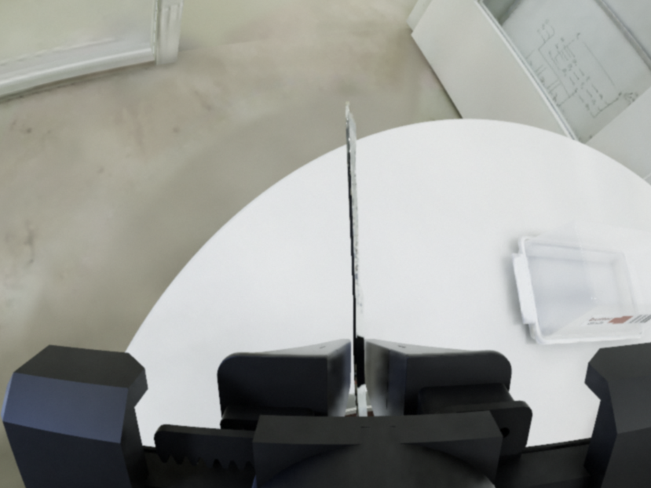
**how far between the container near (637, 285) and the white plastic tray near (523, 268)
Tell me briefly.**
I'd say 0.102 m.

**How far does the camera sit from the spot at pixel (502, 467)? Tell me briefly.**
Close to 0.108 m.

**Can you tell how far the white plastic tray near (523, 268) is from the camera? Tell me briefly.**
0.393 m.

